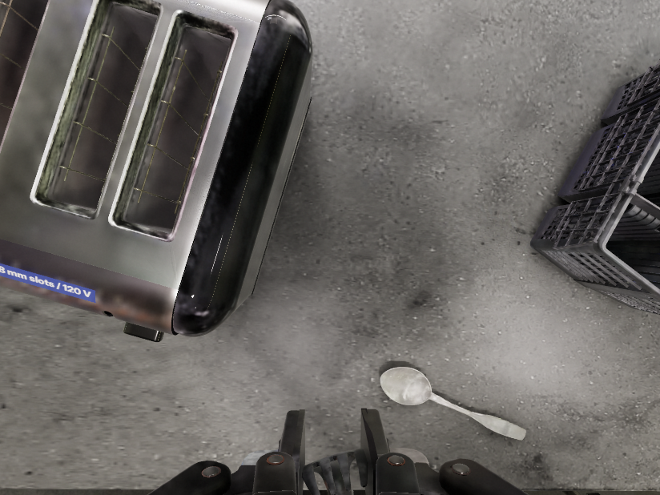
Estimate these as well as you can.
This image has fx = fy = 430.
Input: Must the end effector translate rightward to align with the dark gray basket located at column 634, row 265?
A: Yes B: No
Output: A
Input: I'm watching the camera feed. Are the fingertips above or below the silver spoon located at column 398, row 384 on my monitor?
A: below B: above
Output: A
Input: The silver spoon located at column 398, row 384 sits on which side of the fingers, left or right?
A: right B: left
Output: A
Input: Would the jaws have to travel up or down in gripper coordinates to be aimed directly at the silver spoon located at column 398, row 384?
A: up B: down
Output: B
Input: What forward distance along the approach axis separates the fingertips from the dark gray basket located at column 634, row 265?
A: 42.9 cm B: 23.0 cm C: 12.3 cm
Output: B
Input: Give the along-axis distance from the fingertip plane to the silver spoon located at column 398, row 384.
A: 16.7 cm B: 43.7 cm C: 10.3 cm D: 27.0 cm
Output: D
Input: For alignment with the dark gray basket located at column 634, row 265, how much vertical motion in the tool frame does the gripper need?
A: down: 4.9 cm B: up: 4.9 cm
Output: B
